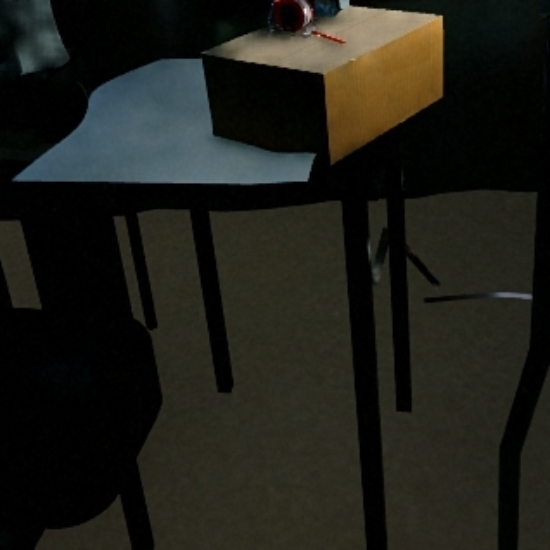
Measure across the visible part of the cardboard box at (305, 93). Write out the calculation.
True size ~ 34.6 cm
Opposite edges: (211, 117), (442, 60)
Size in the image = sqrt((442 - 211)**2 + (117 - 60)**2) = 238 px
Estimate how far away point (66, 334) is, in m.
1.760
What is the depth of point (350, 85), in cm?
106.3
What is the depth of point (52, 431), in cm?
149.2
